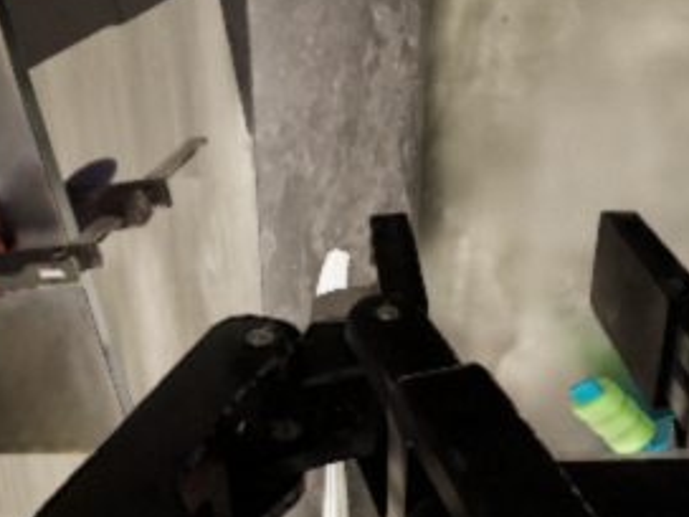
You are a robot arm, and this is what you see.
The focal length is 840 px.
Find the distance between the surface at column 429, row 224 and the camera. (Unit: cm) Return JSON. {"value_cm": 59.8}
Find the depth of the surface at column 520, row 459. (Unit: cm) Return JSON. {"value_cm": 8.9}
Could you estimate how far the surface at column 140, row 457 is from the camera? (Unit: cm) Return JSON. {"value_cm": 9.6}
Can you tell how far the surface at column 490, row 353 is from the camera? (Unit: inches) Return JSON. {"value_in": 25.9}
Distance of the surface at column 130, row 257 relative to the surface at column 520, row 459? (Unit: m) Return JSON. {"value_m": 1.517}
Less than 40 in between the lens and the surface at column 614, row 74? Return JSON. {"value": true}
